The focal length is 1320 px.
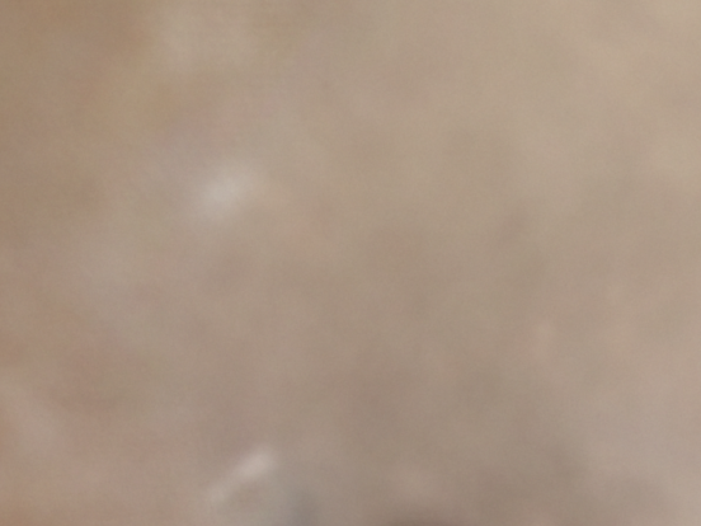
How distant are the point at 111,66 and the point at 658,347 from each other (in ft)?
0.157

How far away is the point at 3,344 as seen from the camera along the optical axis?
110mm

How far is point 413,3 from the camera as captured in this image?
0.098 m

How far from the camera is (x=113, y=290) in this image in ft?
0.352

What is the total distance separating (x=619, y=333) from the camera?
4.07 inches

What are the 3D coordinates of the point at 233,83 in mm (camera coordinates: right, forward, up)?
(-9, 101, 14)

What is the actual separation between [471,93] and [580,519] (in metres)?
0.036

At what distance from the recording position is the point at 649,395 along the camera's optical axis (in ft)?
0.343

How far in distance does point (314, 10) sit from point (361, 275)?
0.068 feet

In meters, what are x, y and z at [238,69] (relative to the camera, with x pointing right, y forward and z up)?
(-0.009, 0.101, 0.015)

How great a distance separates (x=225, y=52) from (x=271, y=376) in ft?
0.086

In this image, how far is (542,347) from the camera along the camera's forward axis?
0.343 ft

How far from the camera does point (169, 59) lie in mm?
101

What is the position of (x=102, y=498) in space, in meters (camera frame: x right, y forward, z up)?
(-0.021, 0.113, -0.020)

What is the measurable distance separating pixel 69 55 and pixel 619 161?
43 millimetres

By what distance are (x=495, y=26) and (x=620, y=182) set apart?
0.050 ft

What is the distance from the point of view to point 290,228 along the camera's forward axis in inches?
4.10

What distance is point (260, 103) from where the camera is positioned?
0.333 feet
